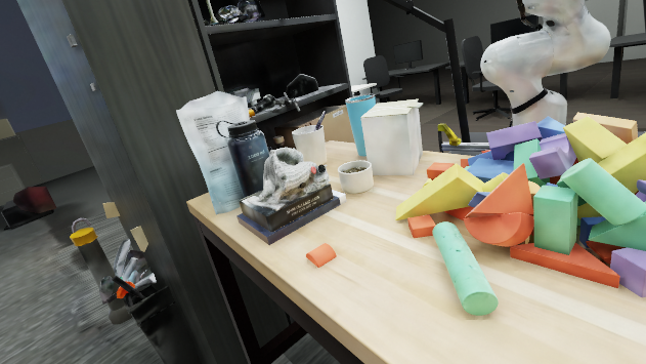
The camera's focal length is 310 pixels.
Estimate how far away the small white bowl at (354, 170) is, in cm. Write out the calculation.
Actual size ~ 7.6 cm
Edge pixels: (339, 179), (372, 175)
Size in the image = sqrt((372 - 339)**2 + (179 - 175)**2) = 33 px
Distance from the camera = focal length * actual size / size in the image = 310 * 7.6 / 33 = 71.4 cm
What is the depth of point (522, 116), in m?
0.775
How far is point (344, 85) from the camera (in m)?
1.813
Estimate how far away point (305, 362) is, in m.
1.400
